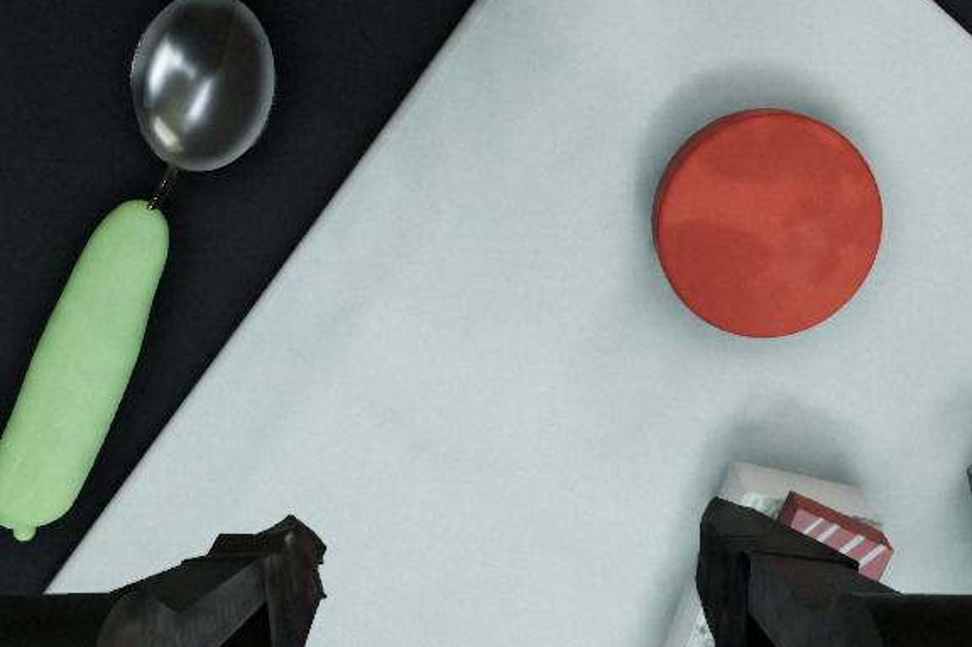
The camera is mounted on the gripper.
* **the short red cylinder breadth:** 0.051 meters
